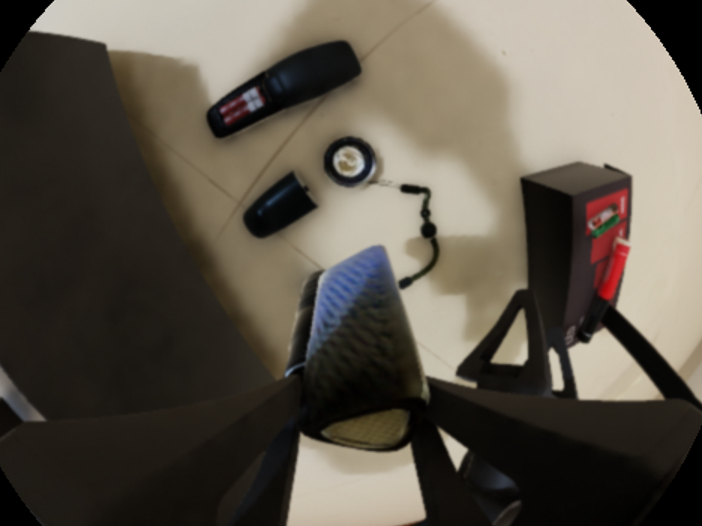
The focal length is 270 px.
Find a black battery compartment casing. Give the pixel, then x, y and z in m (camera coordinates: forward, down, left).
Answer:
[257, 93], at (0.207, -0.158, 0.085)

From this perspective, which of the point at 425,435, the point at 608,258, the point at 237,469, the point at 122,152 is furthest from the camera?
the point at 608,258

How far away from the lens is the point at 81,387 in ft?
0.29

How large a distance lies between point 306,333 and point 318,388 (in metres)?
0.15

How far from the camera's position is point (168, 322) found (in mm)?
187

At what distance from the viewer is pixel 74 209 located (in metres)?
0.12

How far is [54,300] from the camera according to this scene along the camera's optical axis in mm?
89

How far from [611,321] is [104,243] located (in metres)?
0.51

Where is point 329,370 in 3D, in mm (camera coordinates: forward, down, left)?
(73, 31, 6)

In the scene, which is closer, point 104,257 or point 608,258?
point 104,257

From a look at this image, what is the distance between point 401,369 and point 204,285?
252 millimetres

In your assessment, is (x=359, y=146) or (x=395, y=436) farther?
(x=359, y=146)

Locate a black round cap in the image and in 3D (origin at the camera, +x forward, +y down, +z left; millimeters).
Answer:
[356,165], at (240, -90, -5)

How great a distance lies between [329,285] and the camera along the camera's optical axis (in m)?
0.12

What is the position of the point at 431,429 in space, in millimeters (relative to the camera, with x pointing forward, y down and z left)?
(64, 47, -23)

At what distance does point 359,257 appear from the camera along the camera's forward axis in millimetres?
122

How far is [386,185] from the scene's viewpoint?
26.5cm

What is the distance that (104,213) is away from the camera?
14.4cm

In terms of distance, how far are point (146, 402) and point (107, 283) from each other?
8.8 centimetres
